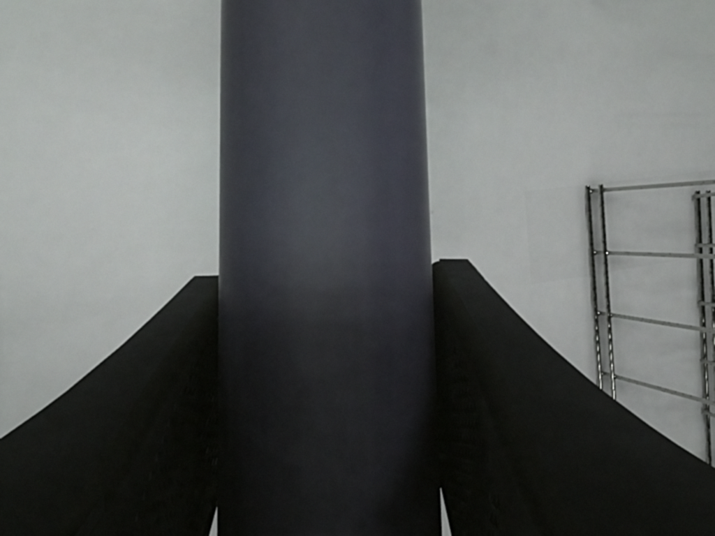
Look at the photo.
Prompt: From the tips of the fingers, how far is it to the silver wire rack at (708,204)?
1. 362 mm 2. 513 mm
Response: 1.

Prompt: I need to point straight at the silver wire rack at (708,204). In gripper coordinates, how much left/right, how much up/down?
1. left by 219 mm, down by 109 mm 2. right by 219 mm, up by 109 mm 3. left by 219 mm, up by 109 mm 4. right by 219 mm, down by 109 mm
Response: 4.

